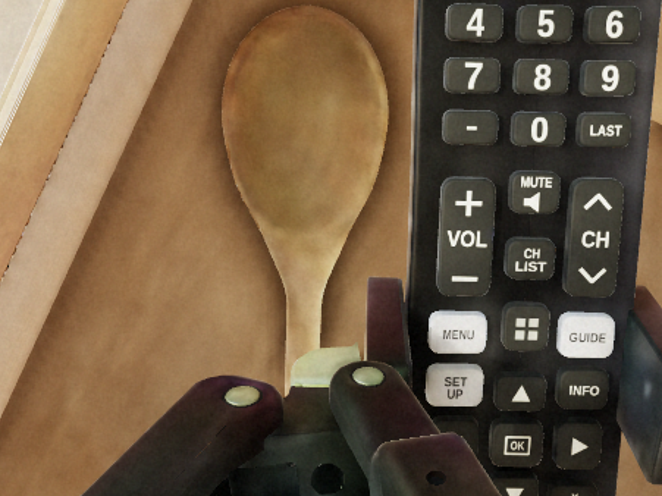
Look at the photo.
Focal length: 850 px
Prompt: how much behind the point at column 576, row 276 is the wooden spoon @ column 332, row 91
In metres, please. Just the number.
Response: 0.139

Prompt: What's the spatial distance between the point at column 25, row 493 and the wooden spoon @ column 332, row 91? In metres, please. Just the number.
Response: 0.178

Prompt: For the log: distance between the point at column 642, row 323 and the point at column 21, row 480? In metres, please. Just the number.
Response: 0.237

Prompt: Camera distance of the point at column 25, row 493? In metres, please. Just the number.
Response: 0.307

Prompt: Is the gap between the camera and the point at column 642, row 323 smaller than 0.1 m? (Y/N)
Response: N

